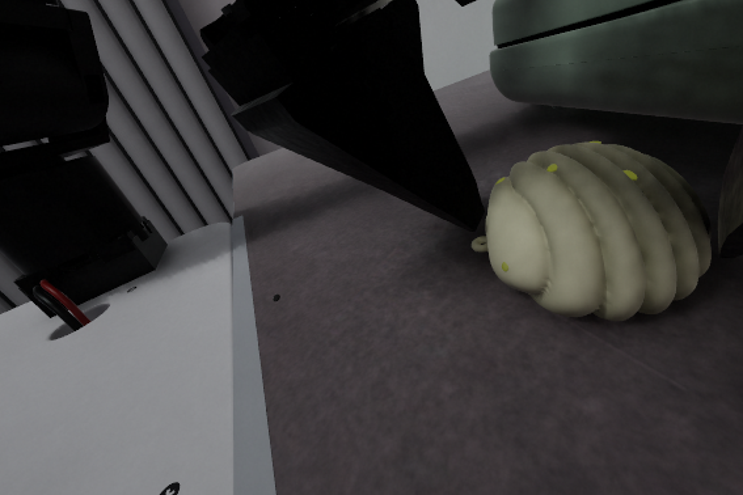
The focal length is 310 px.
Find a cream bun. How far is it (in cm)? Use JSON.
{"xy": [616, 208], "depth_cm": 6.6}
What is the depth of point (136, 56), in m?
0.883
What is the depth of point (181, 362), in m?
0.107
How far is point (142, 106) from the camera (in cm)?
90.9
